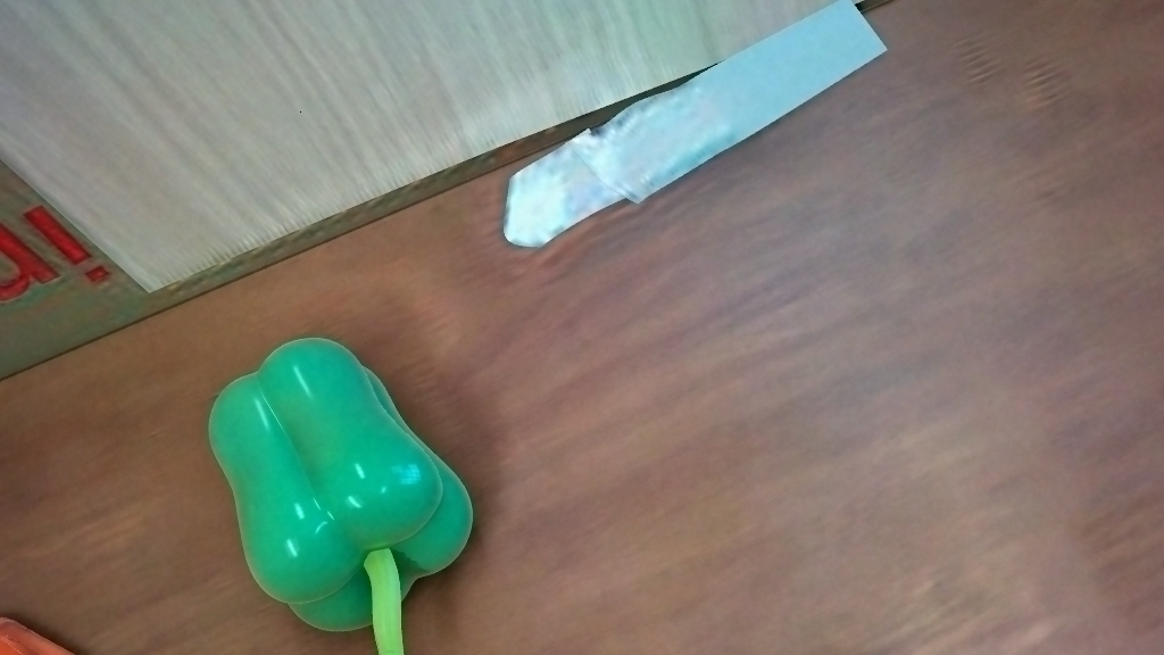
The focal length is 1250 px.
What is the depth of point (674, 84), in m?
0.327
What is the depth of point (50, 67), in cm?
27.0
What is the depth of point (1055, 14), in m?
0.301
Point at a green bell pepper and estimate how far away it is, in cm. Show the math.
Position in the image: (356, 533)
Edge pixels: (236, 379), (407, 592)
Apparent size = √((407 − 236)² + (592 − 379)²) = 273 px
Physical size ≈ 6.0 cm
Depth = focal length × physical size ÷ apparent size = 1250 × 6.0 ÷ 273 = 27.5 cm
